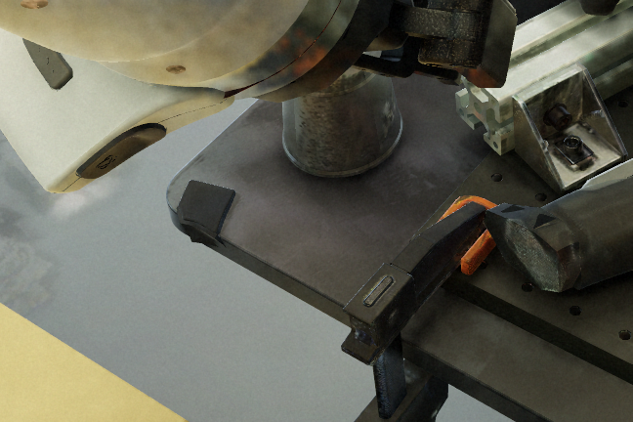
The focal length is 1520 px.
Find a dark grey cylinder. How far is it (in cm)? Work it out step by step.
Location: (566, 236)
Opposite edges: (560, 198), (590, 285)
Size in pixels = √((590 − 560)² + (285 − 198)²) = 92 px
Actual size ≈ 4.2 cm
Distance = focal length × actual size / size in pixels = 1520 × 4.2 / 92 = 69.4 cm
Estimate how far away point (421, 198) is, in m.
0.773
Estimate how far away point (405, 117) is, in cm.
81.3
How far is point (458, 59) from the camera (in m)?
0.519
